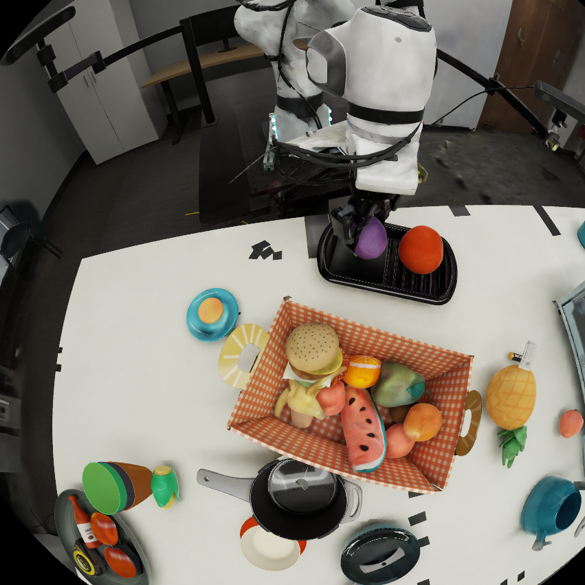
The pear plush toy at (397, 377) sits 299 millimetres from the camera.
In camera coordinates, the toy hamburger at (312, 352) has a depth of 297 millimetres.
The distance from the pear plush toy at (397, 377) to the pineapple toy at (518, 396) is 193 millimetres.
The camera is separated from the pineapple toy at (518, 396) by 250 millimetres.
From the camera's viewpoint, the closer of point (222, 207) and the small red toy fruit at (575, 421) is the small red toy fruit at (575, 421).
Between point (348, 59) and the black saucepan at (286, 519), the nearer to the camera turns out to be point (348, 59).
